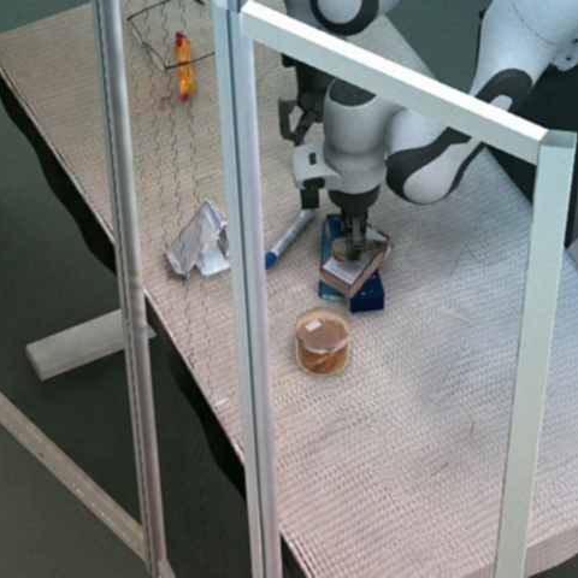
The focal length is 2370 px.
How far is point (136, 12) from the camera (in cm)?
392.5
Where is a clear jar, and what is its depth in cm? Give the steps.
Position in the image: (317, 367)
Opposite edges: (296, 357), (348, 357)
Apparent size = 348 - 296 = 52 px
Physical size ~ 7.6 cm
Depth = focal length * physical size / apparent size = 2370 * 7.6 / 52 = 346.4 cm
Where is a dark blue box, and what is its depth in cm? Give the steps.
Position in the image: (360, 300)
Opposite edges: (345, 298), (382, 288)
Apparent size = sqrt((382 - 345)**2 + (298 - 288)**2) = 38 px
Physical size ~ 5.7 cm
Depth = focal length * physical size / apparent size = 2370 * 5.7 / 38 = 355.5 cm
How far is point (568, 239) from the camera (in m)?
4.227
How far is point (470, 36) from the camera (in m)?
4.842
